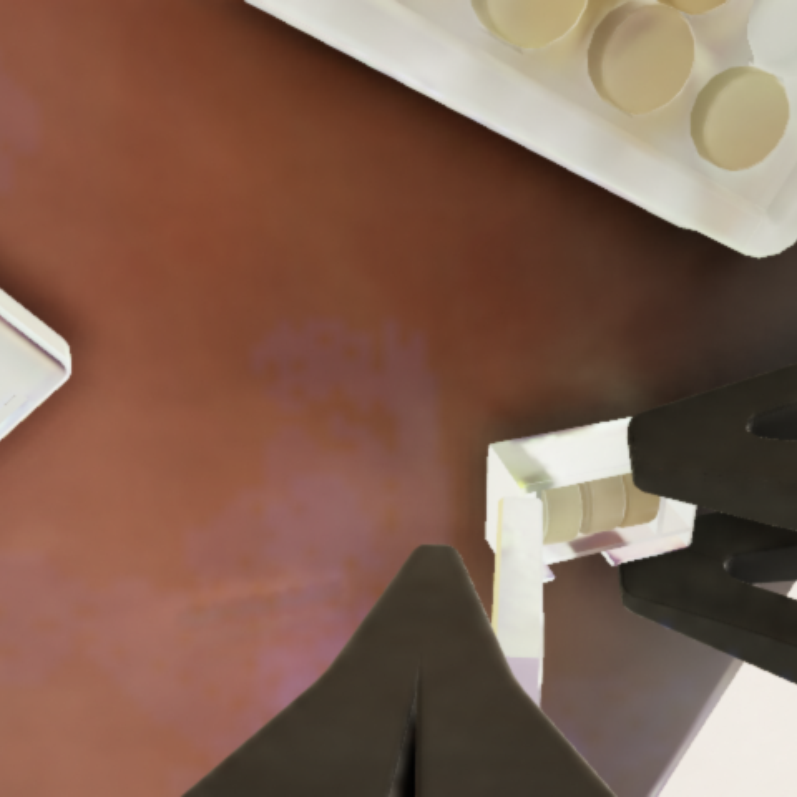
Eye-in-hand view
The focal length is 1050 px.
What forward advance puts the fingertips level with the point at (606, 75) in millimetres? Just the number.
20
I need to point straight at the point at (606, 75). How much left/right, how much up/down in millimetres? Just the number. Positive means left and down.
(-17, -52)
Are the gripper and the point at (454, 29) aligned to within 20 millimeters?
no
